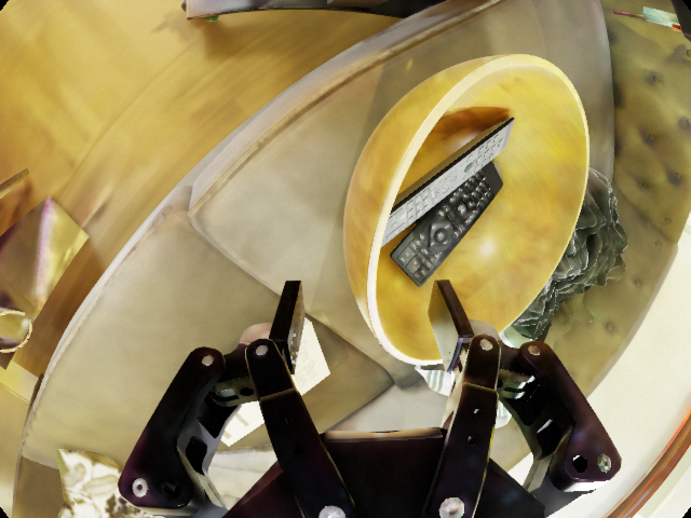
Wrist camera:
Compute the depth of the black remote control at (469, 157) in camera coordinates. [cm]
23.6cm
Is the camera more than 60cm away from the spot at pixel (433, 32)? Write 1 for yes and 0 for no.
0
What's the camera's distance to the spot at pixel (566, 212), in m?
0.268m
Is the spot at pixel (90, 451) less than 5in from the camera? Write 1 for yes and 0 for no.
0
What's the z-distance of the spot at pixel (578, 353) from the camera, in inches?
19.3in
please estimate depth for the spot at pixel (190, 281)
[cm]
28.5cm
